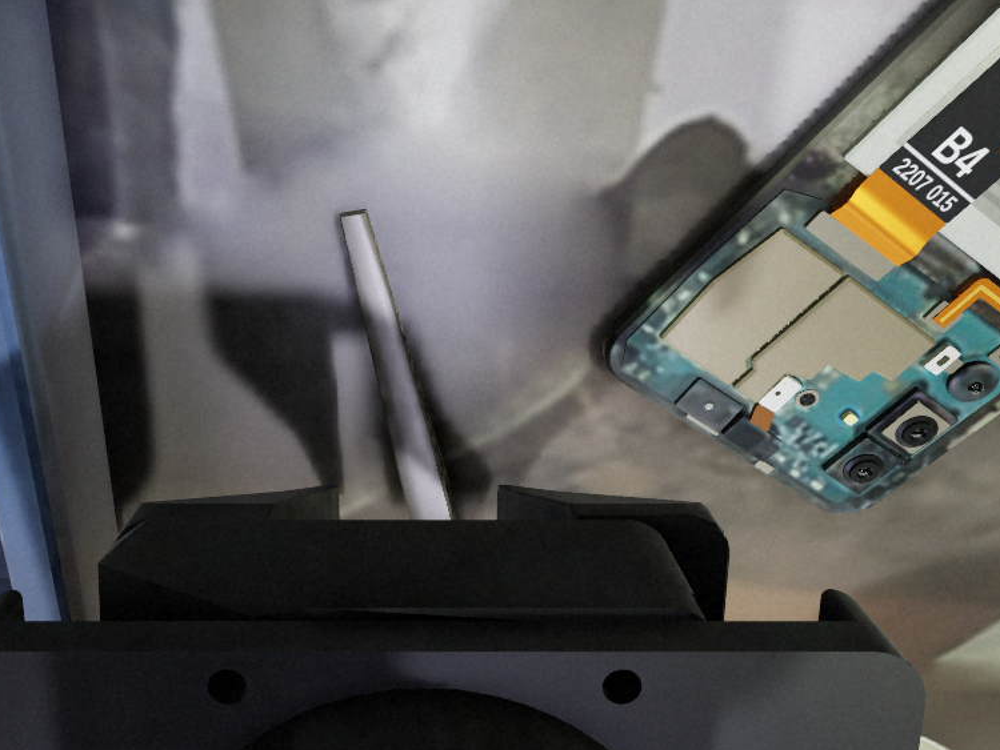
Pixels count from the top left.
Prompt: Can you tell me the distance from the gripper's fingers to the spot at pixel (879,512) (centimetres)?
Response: 10.1

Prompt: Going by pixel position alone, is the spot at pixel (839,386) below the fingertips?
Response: no

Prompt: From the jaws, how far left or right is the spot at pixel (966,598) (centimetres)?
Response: right by 12.8

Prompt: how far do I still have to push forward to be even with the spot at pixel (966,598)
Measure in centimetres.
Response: 1.7

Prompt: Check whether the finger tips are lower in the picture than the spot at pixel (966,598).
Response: no

